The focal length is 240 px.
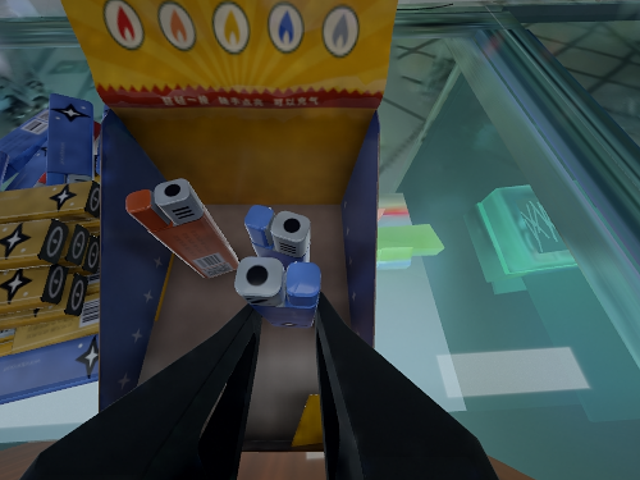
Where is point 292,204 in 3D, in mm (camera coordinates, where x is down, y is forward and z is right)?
(-28, 191, -23)

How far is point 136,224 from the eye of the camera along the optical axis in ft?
0.425

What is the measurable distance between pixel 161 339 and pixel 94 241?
0.078 meters

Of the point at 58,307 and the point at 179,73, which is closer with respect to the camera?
the point at 179,73

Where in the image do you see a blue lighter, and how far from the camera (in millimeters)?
[291,286], 68 millimeters

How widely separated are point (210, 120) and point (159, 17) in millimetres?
41

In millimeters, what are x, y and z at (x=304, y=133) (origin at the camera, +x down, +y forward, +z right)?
(-58, 132, -10)

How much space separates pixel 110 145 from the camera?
0.111 m

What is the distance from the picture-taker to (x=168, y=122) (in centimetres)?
12.0

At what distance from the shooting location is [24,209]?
136mm

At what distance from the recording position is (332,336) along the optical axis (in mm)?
69

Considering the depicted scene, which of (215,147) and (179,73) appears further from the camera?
(215,147)

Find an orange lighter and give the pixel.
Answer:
(184, 232)

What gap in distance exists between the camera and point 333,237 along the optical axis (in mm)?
181

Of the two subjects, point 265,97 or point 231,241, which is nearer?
point 265,97

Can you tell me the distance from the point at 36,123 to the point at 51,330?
19.0 centimetres

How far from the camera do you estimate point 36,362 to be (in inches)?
4.85

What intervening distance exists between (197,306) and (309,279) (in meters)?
0.117

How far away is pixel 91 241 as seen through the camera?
0.145m
